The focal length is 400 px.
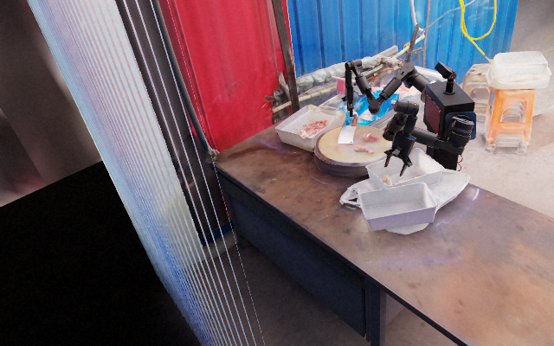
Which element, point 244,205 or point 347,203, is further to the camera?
point 244,205

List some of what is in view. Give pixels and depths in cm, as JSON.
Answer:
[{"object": "white container", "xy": [538, 80], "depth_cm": 318.4}, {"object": "empty white plastic tub", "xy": [389, 206], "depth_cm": 199.6}, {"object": "orange plastic stool", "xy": [517, 104], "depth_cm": 332.5}, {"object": "off-white plastic tub", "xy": [294, 139], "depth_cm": 253.1}, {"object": "round cutting board", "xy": [345, 151], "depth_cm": 227.0}]

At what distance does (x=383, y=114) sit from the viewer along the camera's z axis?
303.5 cm

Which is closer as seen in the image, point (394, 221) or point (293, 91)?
point (394, 221)

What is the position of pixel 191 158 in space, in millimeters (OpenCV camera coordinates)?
(-575, -96, 2697)

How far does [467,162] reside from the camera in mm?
3560

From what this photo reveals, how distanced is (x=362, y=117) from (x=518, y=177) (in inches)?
55.68

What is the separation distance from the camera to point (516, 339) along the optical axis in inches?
53.95

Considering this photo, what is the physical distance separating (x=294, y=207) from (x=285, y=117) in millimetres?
1068

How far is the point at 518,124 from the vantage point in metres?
3.402

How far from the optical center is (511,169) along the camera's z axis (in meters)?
3.394

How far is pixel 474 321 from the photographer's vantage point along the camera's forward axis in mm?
1445

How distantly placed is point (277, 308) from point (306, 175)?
3.051 feet

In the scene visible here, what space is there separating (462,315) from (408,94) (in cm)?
210.3

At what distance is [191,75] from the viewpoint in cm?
248.5

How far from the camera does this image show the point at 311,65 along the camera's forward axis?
314.6 cm

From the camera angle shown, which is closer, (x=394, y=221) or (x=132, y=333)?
(x=394, y=221)

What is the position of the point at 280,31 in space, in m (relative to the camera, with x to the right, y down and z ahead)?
(0.020, -0.938, 2.650)
